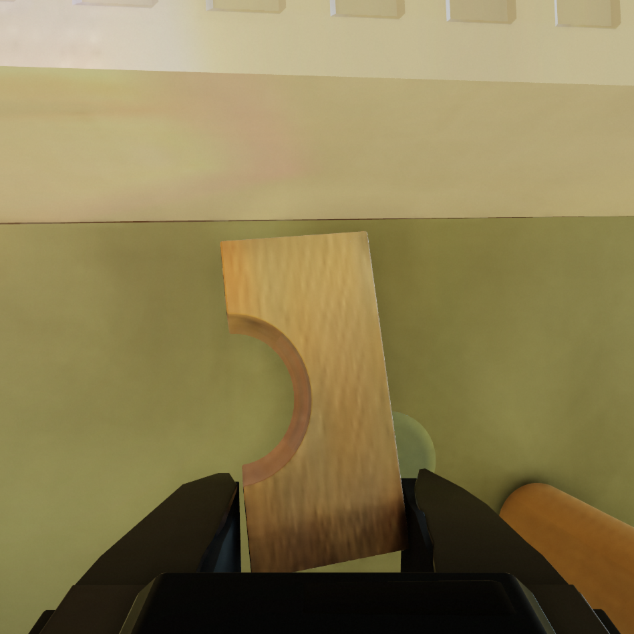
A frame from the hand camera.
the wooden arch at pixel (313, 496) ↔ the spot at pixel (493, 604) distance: 6cm
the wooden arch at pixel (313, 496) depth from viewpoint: 9cm
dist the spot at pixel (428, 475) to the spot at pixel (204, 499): 4cm
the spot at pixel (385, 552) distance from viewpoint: 9cm
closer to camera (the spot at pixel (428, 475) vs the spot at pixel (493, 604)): the spot at pixel (493, 604)
